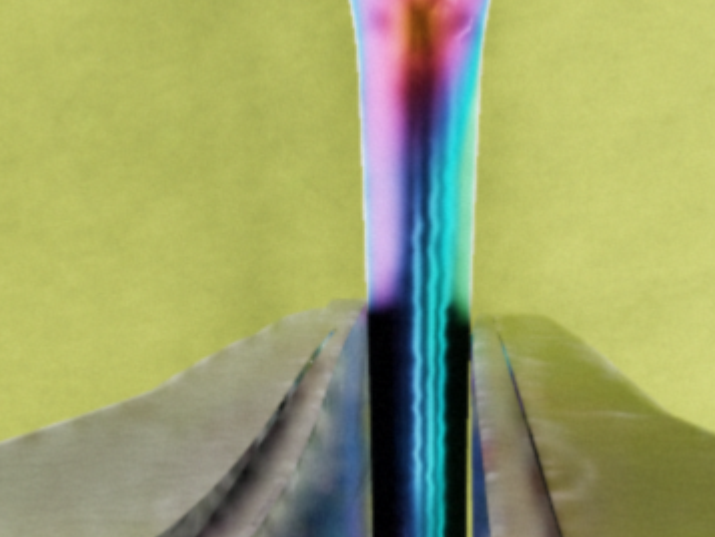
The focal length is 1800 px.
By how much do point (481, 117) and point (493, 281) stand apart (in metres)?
0.01

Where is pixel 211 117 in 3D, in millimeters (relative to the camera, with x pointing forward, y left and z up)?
(161, 13, 13)

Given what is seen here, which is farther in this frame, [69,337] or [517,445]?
[69,337]

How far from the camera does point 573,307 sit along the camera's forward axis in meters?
0.16

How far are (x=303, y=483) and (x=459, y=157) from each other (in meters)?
0.04

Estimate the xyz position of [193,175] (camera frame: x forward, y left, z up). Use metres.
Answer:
(0.162, 0.015, 0.008)

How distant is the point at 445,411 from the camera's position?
4.07 inches

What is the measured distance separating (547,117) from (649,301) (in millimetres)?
19

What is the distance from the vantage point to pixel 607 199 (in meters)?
0.16

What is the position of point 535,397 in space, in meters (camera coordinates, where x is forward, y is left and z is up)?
(0.075, -0.007, -0.005)

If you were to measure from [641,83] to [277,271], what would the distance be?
0.04 metres

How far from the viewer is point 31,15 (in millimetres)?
160

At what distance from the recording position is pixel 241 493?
0.192 ft

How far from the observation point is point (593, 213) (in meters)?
0.16

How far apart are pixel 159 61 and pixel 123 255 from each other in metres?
0.02

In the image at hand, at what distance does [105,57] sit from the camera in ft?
0.53

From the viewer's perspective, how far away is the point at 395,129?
101 mm

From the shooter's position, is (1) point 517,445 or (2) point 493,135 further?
(2) point 493,135

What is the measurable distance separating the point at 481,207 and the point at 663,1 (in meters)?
0.03

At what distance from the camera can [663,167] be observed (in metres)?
0.16
